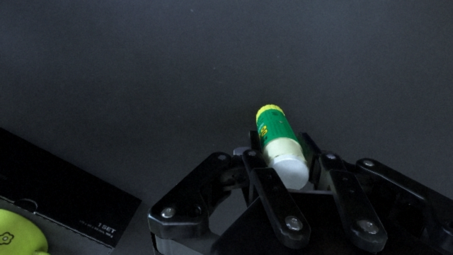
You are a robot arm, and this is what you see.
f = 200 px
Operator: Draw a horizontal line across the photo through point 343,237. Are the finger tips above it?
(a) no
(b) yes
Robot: b
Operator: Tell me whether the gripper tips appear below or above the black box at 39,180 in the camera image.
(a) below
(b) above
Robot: b
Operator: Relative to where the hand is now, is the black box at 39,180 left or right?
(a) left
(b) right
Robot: a
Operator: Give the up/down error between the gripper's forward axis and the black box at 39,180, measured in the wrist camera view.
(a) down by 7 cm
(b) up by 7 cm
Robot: a
